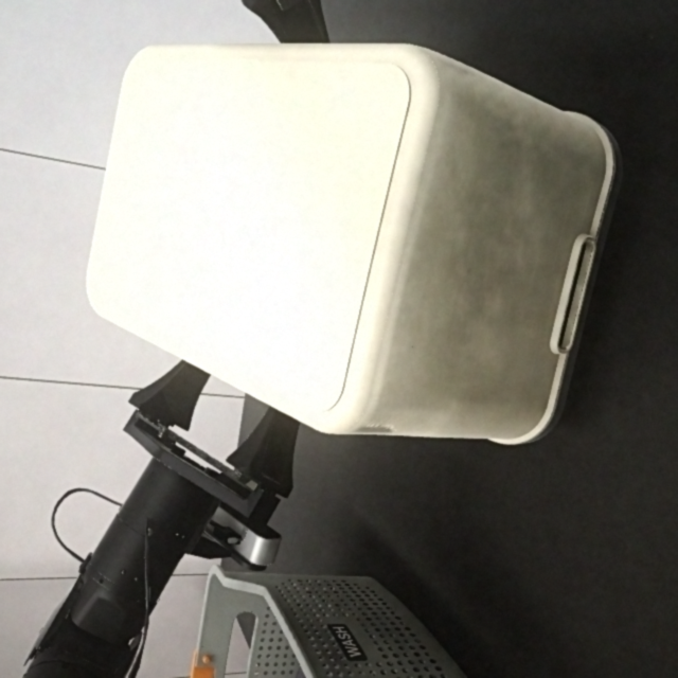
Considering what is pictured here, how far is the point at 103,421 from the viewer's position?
4.509ft

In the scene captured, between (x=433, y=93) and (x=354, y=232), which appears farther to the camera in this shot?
(x=354, y=232)

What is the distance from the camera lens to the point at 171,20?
4.288ft

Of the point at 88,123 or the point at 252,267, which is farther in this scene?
the point at 88,123

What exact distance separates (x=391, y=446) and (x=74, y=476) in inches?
31.82

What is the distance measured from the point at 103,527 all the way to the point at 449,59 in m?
1.295

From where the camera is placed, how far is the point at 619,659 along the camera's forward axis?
49.1cm

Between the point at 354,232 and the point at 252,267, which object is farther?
the point at 252,267

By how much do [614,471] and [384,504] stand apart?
36.5cm

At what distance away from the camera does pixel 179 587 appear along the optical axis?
1471 mm

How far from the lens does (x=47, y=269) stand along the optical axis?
1293 millimetres

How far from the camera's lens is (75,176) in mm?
1280

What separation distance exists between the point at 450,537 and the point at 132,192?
1.421 feet

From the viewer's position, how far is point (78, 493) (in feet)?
4.581

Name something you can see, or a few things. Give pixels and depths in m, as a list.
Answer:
- cream storage basket [448,272]: 0.393 m
- grey perforated laundry basket [297,621]: 0.668 m

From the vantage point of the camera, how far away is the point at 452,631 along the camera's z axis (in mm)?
678

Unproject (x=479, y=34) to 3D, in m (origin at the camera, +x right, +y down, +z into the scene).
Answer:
(0.146, -0.316, 0.742)

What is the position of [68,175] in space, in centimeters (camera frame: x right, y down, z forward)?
(-48.3, -29.2, 127.5)
